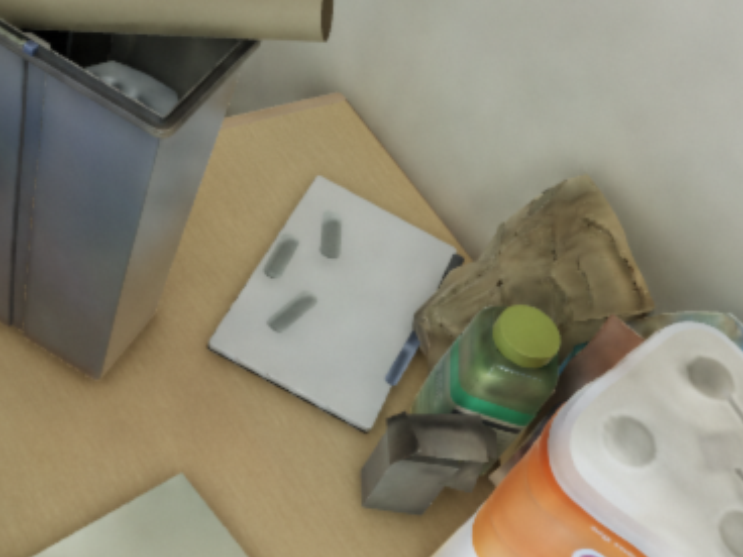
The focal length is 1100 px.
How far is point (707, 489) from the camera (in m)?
0.817
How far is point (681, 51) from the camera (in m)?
0.987
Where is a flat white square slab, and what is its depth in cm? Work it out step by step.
Pixel: (340, 287)
Endpoints: (260, 260), (417, 344)
Apparent size = sqrt((417 - 260)^2 + (344 - 260)^2) = 178 px
True size: about 19.3 cm
Depth = focal length * true size / apparent size = 1100 * 19.3 / 178 = 119.3 cm
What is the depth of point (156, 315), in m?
1.121
